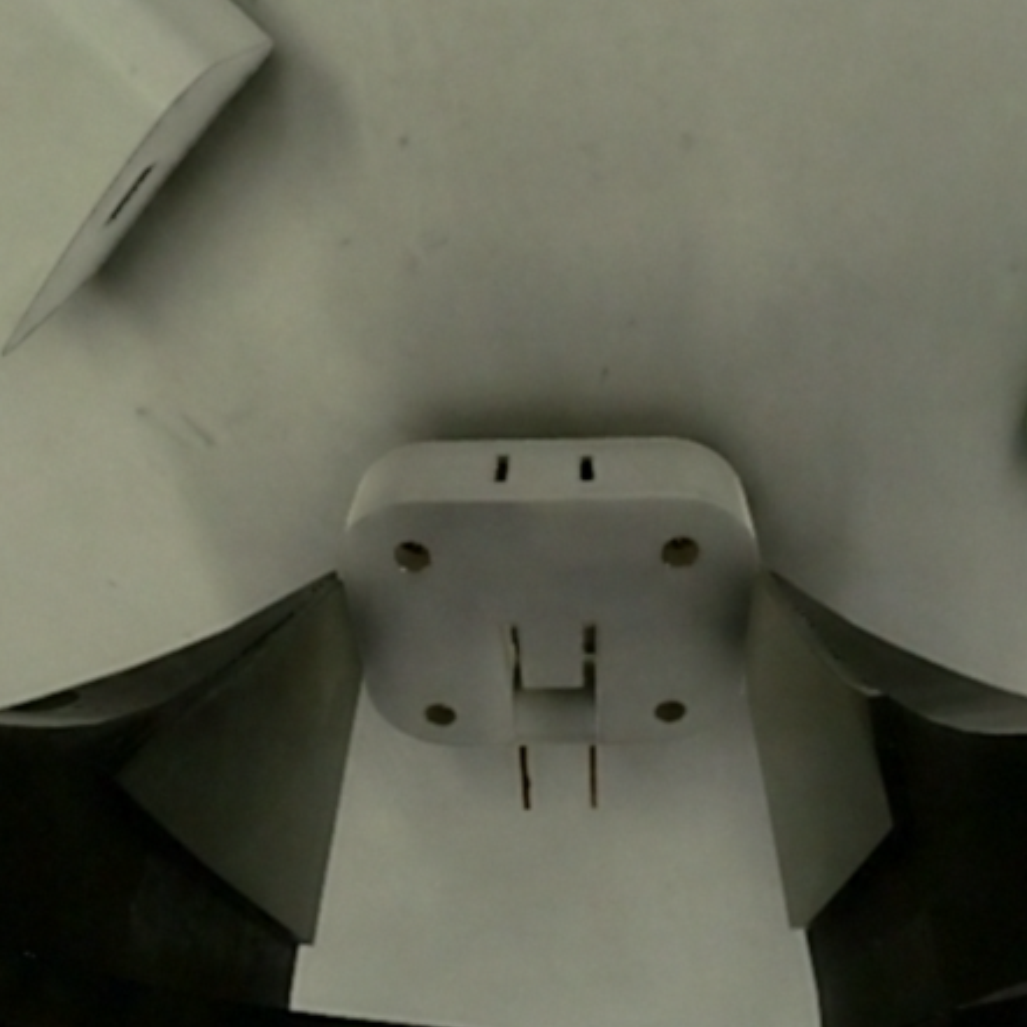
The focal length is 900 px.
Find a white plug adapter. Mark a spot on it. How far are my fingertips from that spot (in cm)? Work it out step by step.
Where the fingertips would meet: pixel (548, 558), depth ~ 13.9 cm
White plug adapter: pixel (571, 543), depth ~ 13.0 cm
Ahead = object depth - fingertip depth = 13.0 - 13.9 = -0.9 cm
Right of the fingertips ~ 0.4 cm
Down from the fingertips ~ -0.4 cm
Distance = sqrt(ahead**2 + right**2 + down**2) = sqrt((-0.9)**2 + 0.4**2 + (-0.4)**2) = 1.1 cm
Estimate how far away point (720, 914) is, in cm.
23.4
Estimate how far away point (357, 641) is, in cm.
13.9
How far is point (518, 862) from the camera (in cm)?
21.6
